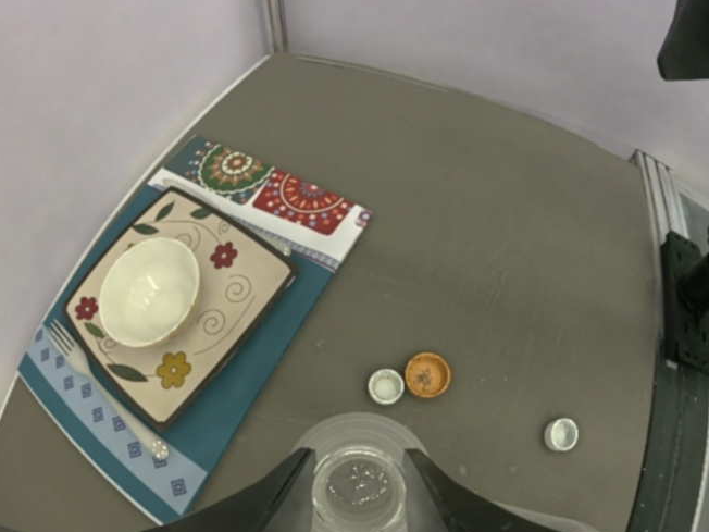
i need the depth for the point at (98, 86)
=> approximately 350 mm
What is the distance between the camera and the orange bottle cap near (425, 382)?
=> approximately 312 mm
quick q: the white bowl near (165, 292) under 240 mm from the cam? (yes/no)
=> no
